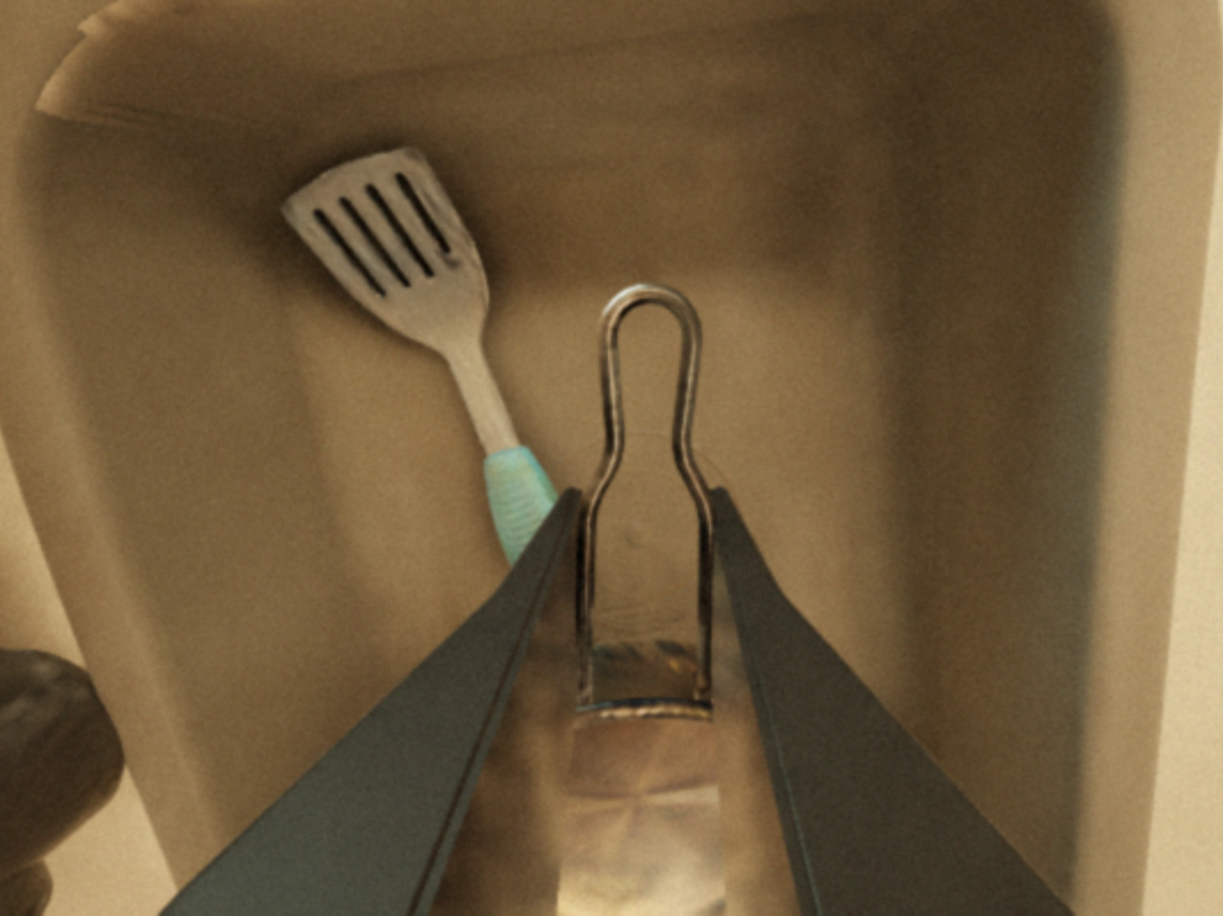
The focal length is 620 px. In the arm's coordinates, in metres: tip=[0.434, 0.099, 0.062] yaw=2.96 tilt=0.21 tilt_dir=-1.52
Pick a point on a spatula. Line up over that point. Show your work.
Spatula: pixel (446, 320)
Where the gripper would land: (670, 436)
Error right in the image ≈ -0.056 m
Error up in the image ≈ 0.030 m
Image right, in the arm's axes = (cos(yaw), sin(yaw)) = (cos(2.96), sin(2.96)) = (-0.984, 0.181)
Image up, in the arm's axes = (-sin(yaw), cos(yaw)) = (-0.181, -0.984)
Move = error right × image right + error up × image up = -0.056 × (-0.984, 0.181) + 0.030 × (-0.181, -0.984) = (0.050, -0.040) m
New position = tip + move = (0.434, 0.099) + (0.050, -0.040) = (0.484, 0.059) m
Distance to move = √(0.050² + (-0.040)²) = 0.064 m
Lined up before moving (within 0.02 m)? 0.064 ≥ 0.02, so no
